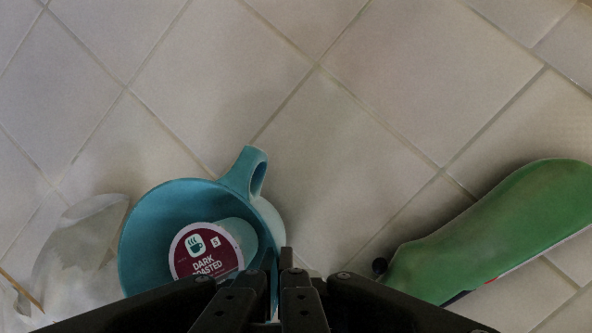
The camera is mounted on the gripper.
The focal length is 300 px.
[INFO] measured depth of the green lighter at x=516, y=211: 16.1 cm
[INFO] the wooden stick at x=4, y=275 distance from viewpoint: 20.4 cm
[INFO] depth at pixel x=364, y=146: 20.2 cm
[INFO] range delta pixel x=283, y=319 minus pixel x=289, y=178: -13.6 cm
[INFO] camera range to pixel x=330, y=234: 20.8 cm
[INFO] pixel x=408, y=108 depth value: 19.5 cm
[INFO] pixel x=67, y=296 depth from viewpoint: 20.8 cm
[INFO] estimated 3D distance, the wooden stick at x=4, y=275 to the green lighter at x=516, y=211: 32.8 cm
